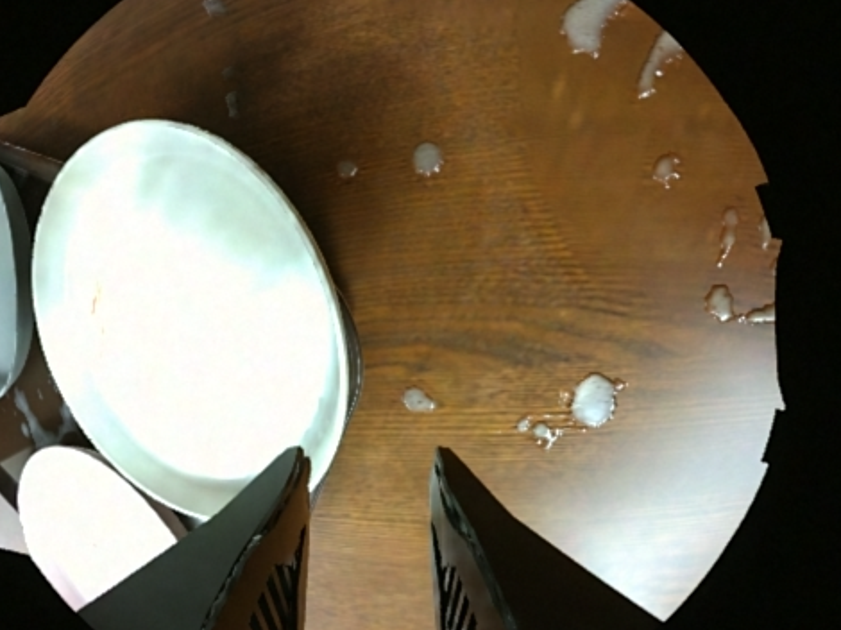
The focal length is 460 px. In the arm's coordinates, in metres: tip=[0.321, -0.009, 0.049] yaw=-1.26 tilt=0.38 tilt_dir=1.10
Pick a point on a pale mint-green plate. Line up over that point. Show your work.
Pale mint-green plate: at (142, 281)
Going straight down, the gripper lands at: (431, 368)
Gap right in the image ≈ -0.131 m
Gap up in the image ≈ 0.038 m
Image right, in the arm's axes = (cos(yaw), sin(yaw)) = (cos(-1.26), sin(-1.26)) = (0.306, -0.952)
Image up, in the arm's axes = (-sin(yaw), cos(yaw)) = (0.952, 0.306)
Move = gap right · image right + gap up · image up = -0.131 · (0.306, -0.952) + 0.038 · (0.952, 0.306) = (-0.004, 0.136) m
Target = tip + move = (0.321, -0.009) + (-0.004, 0.136) = (0.317, 0.127) m
Distance to move = √((-0.004)² + 0.136²) = 0.136 m
Already lined up (within 0.02 m)? 0.136 ≥ 0.02, so no
